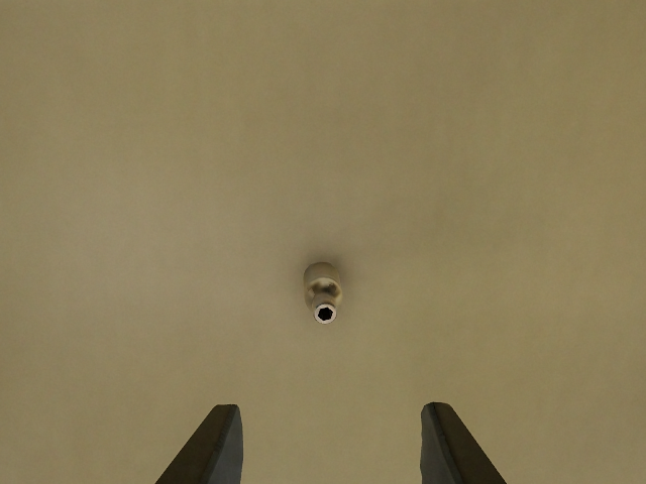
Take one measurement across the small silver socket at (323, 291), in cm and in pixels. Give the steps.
Physical size: about 1.1 cm
Opposite edges: (303, 293), (342, 291)
Size in the image = sqrt((342 - 303)^2 + (293 - 291)^2) = 39 px
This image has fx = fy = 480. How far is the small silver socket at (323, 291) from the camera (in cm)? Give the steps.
Distance from the camera = focal length * physical size / size in the image = 480 * 1.1 / 39 = 13.5 cm
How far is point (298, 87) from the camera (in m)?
0.134
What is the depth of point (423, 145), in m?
0.143
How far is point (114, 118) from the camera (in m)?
0.134
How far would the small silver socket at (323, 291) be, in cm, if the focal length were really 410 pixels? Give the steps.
Distance from the camera = focal length * physical size / size in the image = 410 * 1.1 / 39 = 11.6 cm
